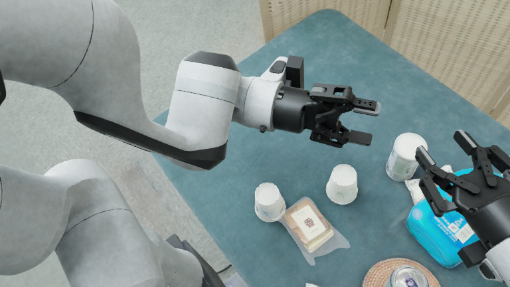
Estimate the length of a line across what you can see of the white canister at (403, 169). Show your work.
Real span ≈ 6.3 cm
Opposite edges: (387, 160), (412, 175)
Apparent span = √((412 - 387)² + (175 - 160)²) = 29 px
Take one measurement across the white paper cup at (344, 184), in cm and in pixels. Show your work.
Real span ≈ 7.2 cm
Opposite edges: (326, 184), (357, 184)
Apparent span = 357 - 326 = 31 px
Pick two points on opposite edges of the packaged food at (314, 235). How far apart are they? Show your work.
Real span ≈ 12.6 cm
Opposite edges: (290, 206), (329, 253)
Apparent span = √((329 - 290)² + (253 - 206)²) = 61 px
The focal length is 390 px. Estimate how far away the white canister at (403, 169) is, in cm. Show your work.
Distance = focal length × real span / apparent span = 390 × 6.3 / 29 = 84.7 cm
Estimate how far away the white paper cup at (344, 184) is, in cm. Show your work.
Distance = focal length × real span / apparent span = 390 × 7.2 / 31 = 90.6 cm
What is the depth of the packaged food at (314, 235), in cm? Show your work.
Distance = focal length × real span / apparent span = 390 × 12.6 / 61 = 80.6 cm
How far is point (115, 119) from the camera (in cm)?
42.7
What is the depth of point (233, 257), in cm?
86.3
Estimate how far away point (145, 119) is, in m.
0.46
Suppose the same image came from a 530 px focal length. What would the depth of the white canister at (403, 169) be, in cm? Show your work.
Distance = focal length × real span / apparent span = 530 × 6.3 / 29 = 115.1 cm
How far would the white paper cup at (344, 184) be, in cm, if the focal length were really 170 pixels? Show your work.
Distance = focal length × real span / apparent span = 170 × 7.2 / 31 = 39.5 cm
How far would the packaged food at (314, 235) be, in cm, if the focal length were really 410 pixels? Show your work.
Distance = focal length × real span / apparent span = 410 × 12.6 / 61 = 84.7 cm
